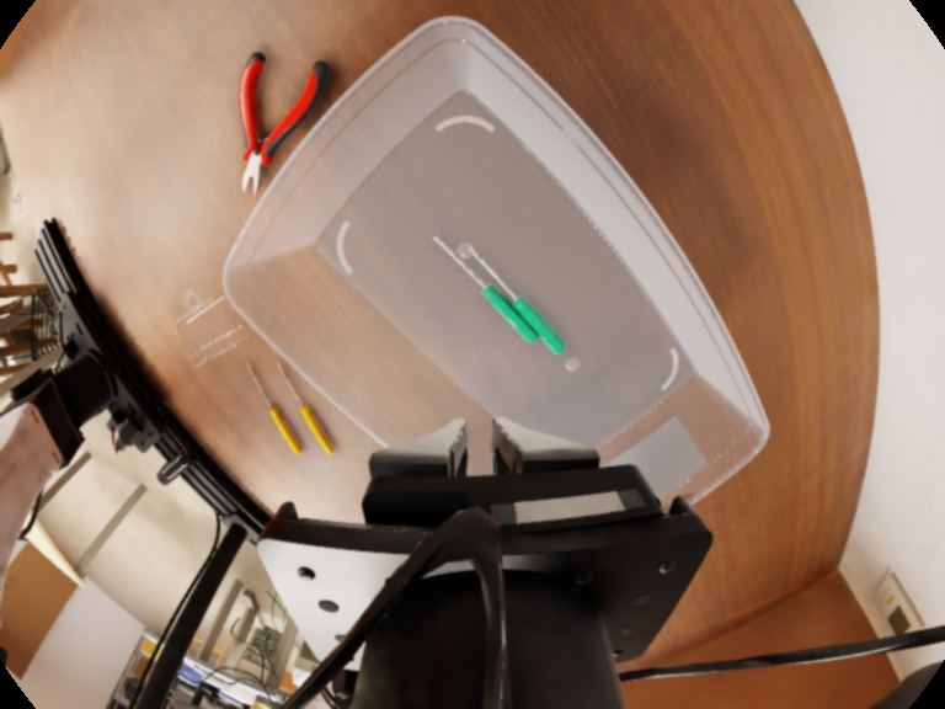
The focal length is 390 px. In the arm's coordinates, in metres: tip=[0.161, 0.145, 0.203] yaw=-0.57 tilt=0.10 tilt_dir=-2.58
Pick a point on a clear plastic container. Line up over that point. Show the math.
Clear plastic container: pixel (418, 331)
Where the gripper would land: (483, 329)
Gap right in the image: about -0.049 m
Gap up in the image: about -0.002 m
Image right, in the arm's axes = (cos(yaw), sin(yaw)) = (cos(-0.57), sin(-0.57)) = (0.842, -0.540)
Image up, in the arm's axes = (-sin(yaw), cos(yaw)) = (0.540, 0.842)
Move = gap right * image right + gap up * image up = -0.049 * (0.842, -0.540) + (-0.002) * (0.540, 0.842) = (-0.042, 0.025) m
New position = tip + move = (0.161, 0.145) + (-0.042, 0.025) = (0.119, 0.170) m
Distance to move = sqrt((-0.042)^2 + 0.025^2) = 0.049 m
Lined up already (within 0.02 m)? 0.049 >= 0.02, so no
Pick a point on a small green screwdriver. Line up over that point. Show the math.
Small green screwdriver: pixel (502, 300)
Where the gripper would land: (483, 329)
Gap right in the image: about 0.013 m
Gap up in the image: about 0.025 m
Image right, in the arm's axes = (cos(yaw), sin(yaw)) = (cos(-0.57), sin(-0.57)) = (0.842, -0.540)
Image up, in the arm's axes = (-sin(yaw), cos(yaw)) = (0.540, 0.842)
Move = gap right * image right + gap up * image up = 0.013 * (0.842, -0.540) + 0.025 * (0.540, 0.842) = (0.024, 0.014) m
New position = tip + move = (0.161, 0.145) + (0.024, 0.014) = (0.185, 0.159) m
Distance to move = sqrt(0.024^2 + 0.014^2) = 0.028 m
Lined up already (within 0.02 m)? 0.028 >= 0.02, so no
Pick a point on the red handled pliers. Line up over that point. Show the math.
Red handled pliers: pixel (252, 143)
Where the gripper would land: (483, 329)
Gap right in the image: about -0.167 m
Gap up in the image: about 0.149 m
Image right, in the arm's axes = (cos(yaw), sin(yaw)) = (cos(-0.57), sin(-0.57)) = (0.842, -0.540)
Image up, in the arm's axes = (-sin(yaw), cos(yaw)) = (0.540, 0.842)
Move = gap right * image right + gap up * image up = -0.167 * (0.842, -0.540) + 0.149 * (0.540, 0.842) = (-0.060, 0.216) m
New position = tip + move = (0.161, 0.145) + (-0.060, 0.216) = (0.101, 0.361) m
Distance to move = sqrt((-0.060)^2 + 0.216^2) = 0.224 m
Lined up already (within 0.02 m)? 0.224 >= 0.02, so no
